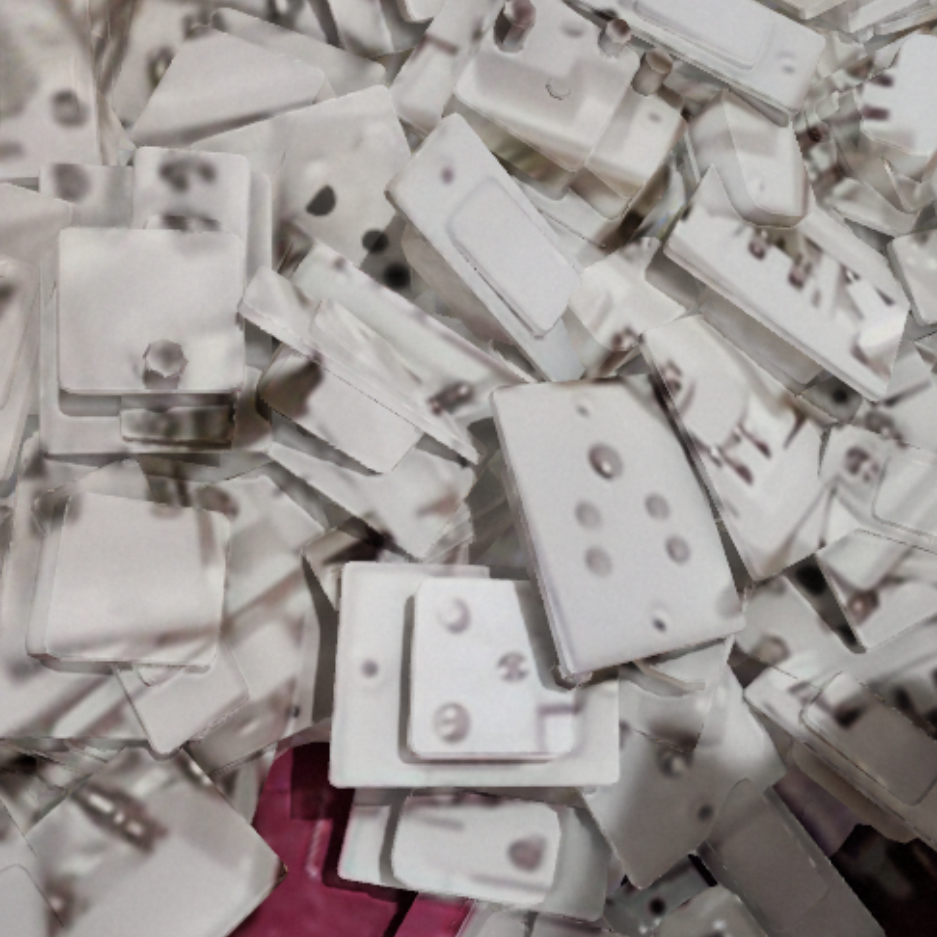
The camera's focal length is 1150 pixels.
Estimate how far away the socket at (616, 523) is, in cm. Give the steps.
Real size ≈ 5.6 cm
Edge pixels: (577, 379), (652, 655)
Apparent size = √((652 − 577)² + (655 − 379)²) = 286 px
Distance = focal length × real size ÷ apparent size = 1150 × 5.6 ÷ 286 = 22.5 cm
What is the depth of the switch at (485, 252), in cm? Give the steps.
Real size ≈ 5.7 cm
Edge pixels: (410, 158), (583, 373)
Apparent size = √((583 − 410)² + (373 − 158)²) = 276 px
Distance = focal length × real size ÷ apparent size = 1150 × 5.7 ÷ 276 = 23.8 cm
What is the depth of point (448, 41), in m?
0.248
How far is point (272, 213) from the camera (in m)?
0.245
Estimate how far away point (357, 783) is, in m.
0.220
